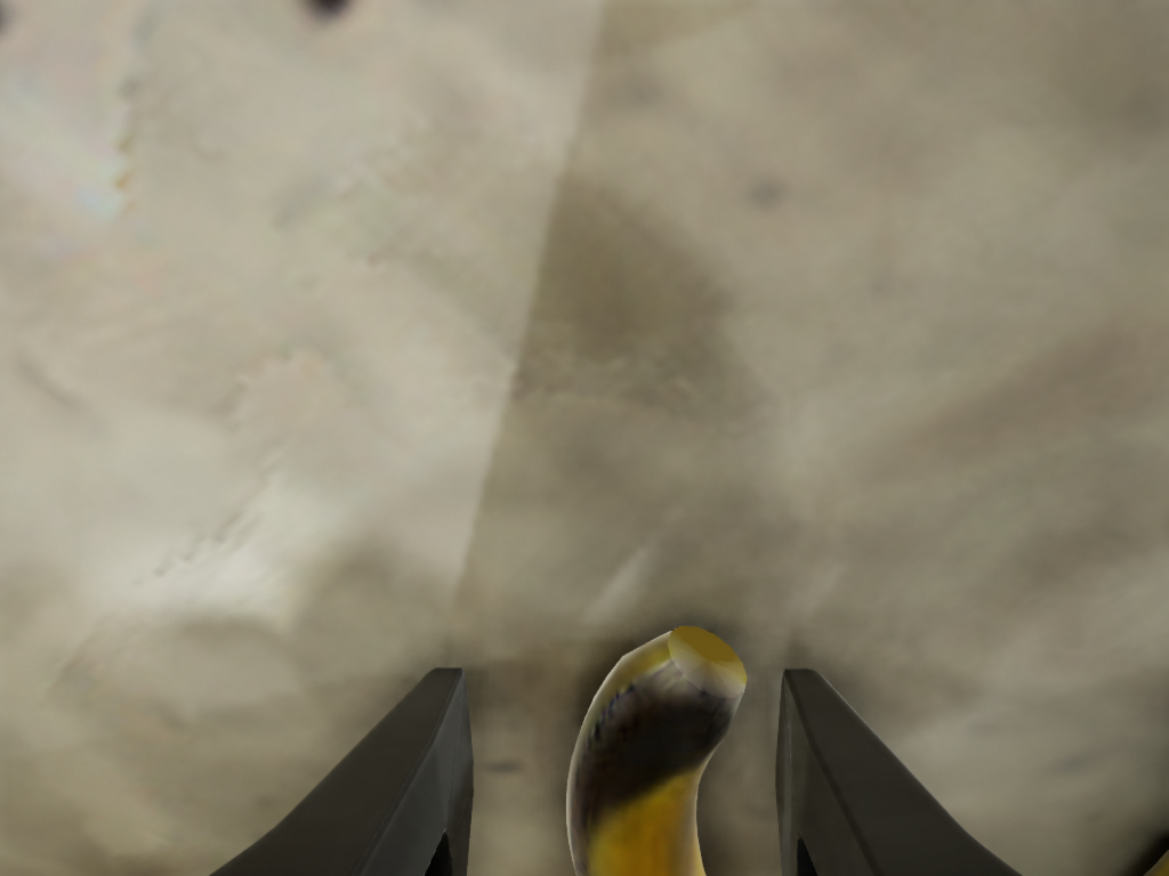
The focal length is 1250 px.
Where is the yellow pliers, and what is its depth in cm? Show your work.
Location: (642, 792)
Endpoints: (577, 738), (706, 765)
Span in the image = √((706 - 577)² + (765 - 738)²) = 132 px
Real span ≈ 1.2 cm
Depth = focal length × real span / span in the image = 1250 × 1.2 / 132 = 11.4 cm
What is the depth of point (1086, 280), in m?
0.088
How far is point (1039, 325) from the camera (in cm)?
9.0
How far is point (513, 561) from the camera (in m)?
0.107
